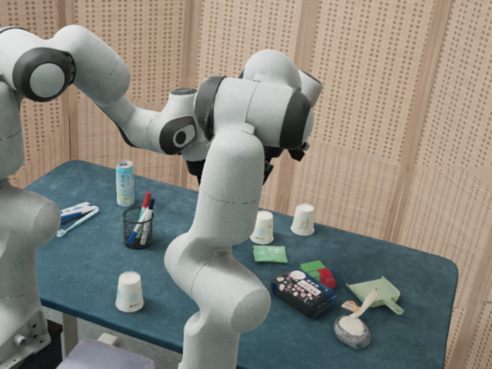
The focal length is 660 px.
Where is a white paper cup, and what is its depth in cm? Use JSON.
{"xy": [125, 295], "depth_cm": 164.8}
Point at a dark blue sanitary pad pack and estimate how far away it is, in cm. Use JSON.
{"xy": [282, 286], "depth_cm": 173.5}
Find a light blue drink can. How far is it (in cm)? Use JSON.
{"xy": [124, 181], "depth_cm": 206.2}
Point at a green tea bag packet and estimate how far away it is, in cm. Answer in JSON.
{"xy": [279, 251], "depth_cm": 195.0}
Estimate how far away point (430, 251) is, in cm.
246.8
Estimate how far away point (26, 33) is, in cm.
127.0
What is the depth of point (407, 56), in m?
2.370
